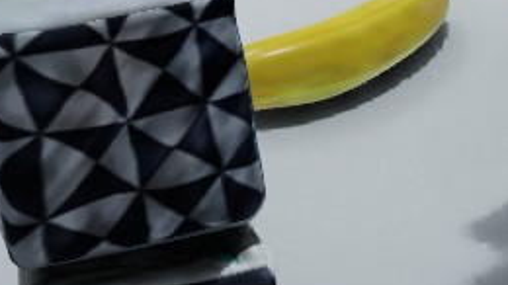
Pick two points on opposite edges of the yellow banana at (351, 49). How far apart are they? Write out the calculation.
Actual size ≈ 3.4 cm
Edges: (337, 15), (364, 81)
Size in the image = √((364 − 337)² + (81 − 15)²) = 71 px
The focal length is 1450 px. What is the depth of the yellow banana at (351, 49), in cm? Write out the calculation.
Distance from the camera = focal length × actual size ÷ size in the image = 1450 × 3.4 ÷ 71 = 69.4 cm
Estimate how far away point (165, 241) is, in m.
0.444
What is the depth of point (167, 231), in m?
0.439
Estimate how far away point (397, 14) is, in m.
0.710
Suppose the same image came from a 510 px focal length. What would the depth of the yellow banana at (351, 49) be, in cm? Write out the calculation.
Distance from the camera = focal length × actual size ÷ size in the image = 510 × 3.4 ÷ 71 = 24.4 cm
